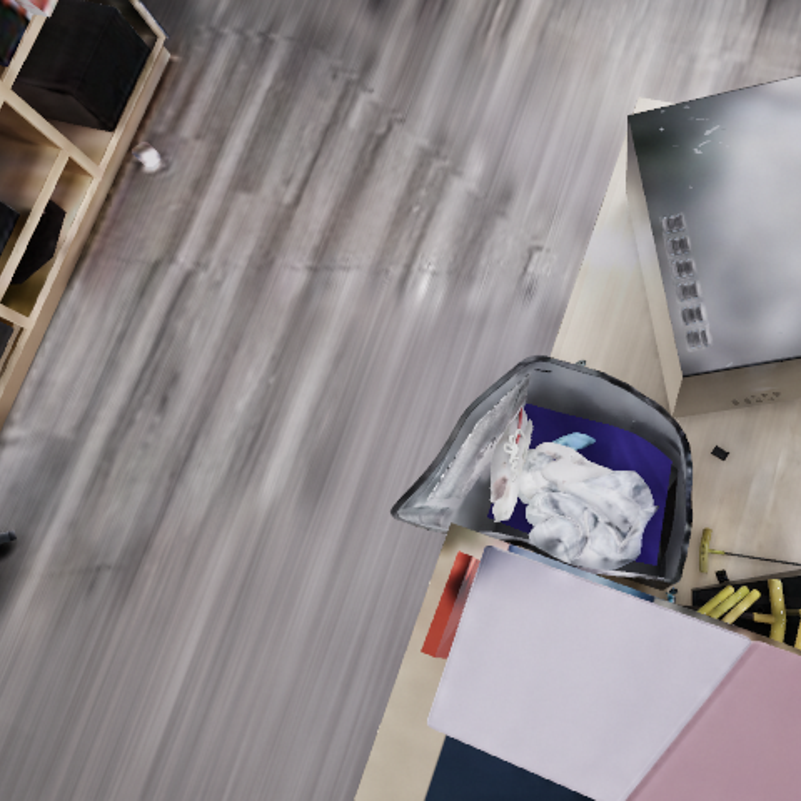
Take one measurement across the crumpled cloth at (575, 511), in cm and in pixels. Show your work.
Physical size ≈ 19.5 cm
Opposite edges: (520, 499), (644, 527)
Size in the image = √((644 - 520)² + (527 - 499)²) = 127 px
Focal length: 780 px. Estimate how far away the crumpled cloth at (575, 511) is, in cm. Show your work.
Depth = focal length · physical size / size in the image = 780 · 19.5 / 127 = 119.8 cm
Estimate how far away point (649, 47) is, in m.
2.642
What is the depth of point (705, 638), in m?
0.779
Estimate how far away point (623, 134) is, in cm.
258.0
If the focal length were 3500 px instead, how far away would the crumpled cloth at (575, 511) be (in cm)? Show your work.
Depth = focal length · physical size / size in the image = 3500 · 19.5 / 127 = 537.4 cm
